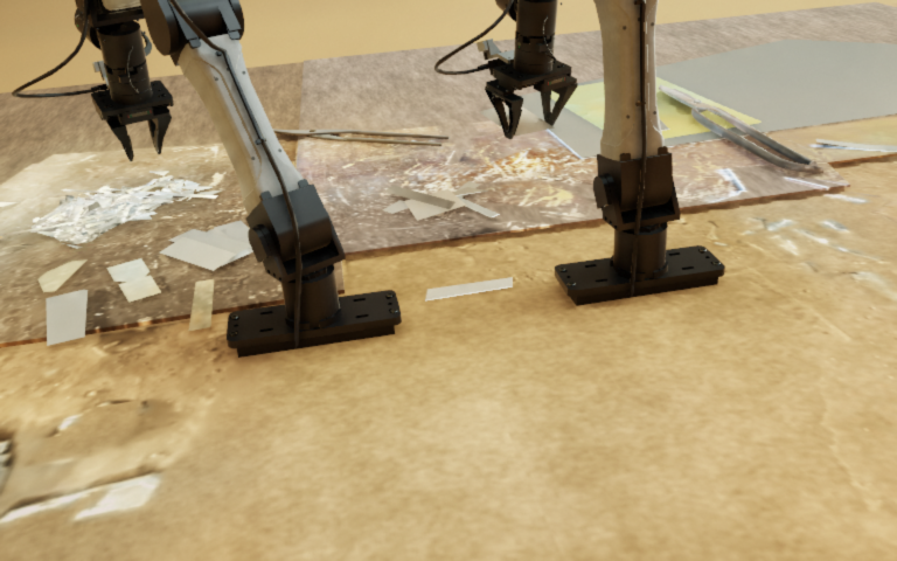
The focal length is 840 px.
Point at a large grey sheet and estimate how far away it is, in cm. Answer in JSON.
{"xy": [862, 77], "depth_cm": 174.9}
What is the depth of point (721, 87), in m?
1.75
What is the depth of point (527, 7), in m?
1.17
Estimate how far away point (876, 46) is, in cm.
197.2
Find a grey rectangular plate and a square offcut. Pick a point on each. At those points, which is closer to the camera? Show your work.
Grey rectangular plate: at (71, 327), depth ≈ 102.5 cm
Square offcut: at (416, 209), depth ≈ 127.0 cm
Depths: 102.5 < 127.0
Answer: grey rectangular plate
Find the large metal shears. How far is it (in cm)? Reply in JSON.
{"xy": [802, 160], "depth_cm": 132.7}
